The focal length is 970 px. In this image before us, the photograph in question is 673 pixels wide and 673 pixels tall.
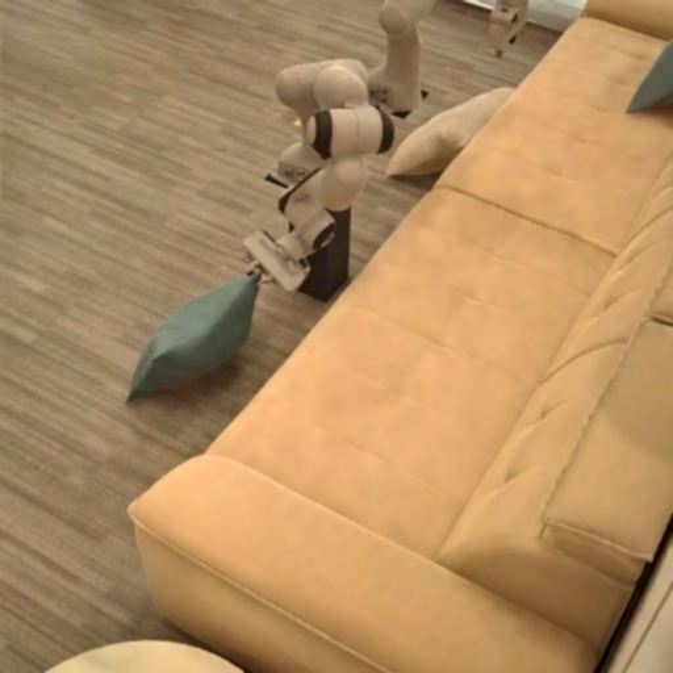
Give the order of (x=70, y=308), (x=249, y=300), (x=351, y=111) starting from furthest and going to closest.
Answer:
(x=70, y=308) → (x=249, y=300) → (x=351, y=111)

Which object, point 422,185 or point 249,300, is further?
point 422,185

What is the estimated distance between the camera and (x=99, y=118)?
150.22 inches

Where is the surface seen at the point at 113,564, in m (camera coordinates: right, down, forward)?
(-0.572, 0.585, 2.493)

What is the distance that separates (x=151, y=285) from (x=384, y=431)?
3.964 ft

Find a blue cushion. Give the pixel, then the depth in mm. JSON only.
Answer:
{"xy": [187, 355], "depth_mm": 2576}

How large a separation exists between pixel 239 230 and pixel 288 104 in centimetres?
82.7

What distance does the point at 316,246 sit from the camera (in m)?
2.729

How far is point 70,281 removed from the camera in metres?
3.192

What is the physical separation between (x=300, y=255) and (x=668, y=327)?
3.550 feet

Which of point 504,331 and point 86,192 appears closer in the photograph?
point 504,331

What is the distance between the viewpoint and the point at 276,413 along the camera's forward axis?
7.636 ft

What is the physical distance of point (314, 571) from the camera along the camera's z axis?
189.6 centimetres

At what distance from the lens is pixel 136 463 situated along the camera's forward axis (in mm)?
2708

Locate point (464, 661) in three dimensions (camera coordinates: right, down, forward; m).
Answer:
(0.235, 0.595, 1.779)

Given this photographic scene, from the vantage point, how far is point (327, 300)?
314.8 cm

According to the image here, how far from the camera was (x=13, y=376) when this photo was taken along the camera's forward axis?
9.556 ft

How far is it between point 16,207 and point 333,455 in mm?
1801
